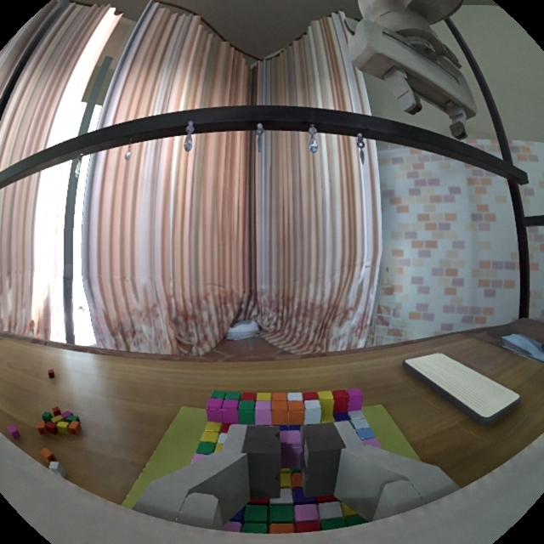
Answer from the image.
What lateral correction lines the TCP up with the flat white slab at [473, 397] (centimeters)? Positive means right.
19.3
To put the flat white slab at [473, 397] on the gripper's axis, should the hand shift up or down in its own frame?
down
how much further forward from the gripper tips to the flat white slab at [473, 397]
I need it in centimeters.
9.8
